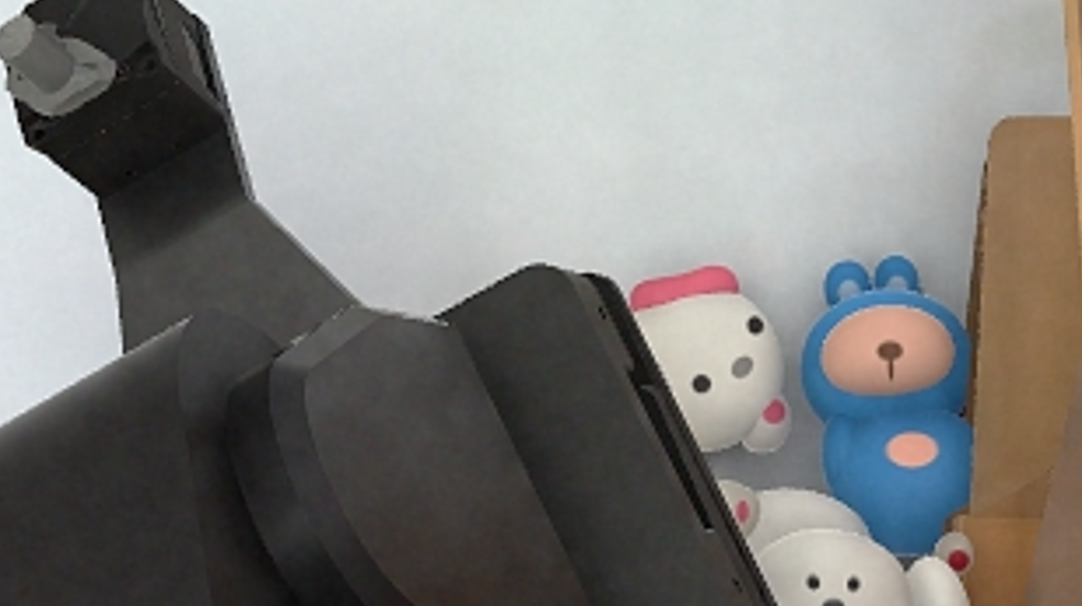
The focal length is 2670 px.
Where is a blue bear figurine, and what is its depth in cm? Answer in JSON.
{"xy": [891, 436], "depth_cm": 51.6}
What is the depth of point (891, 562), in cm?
48.5
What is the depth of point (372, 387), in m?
0.329
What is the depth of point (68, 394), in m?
0.315
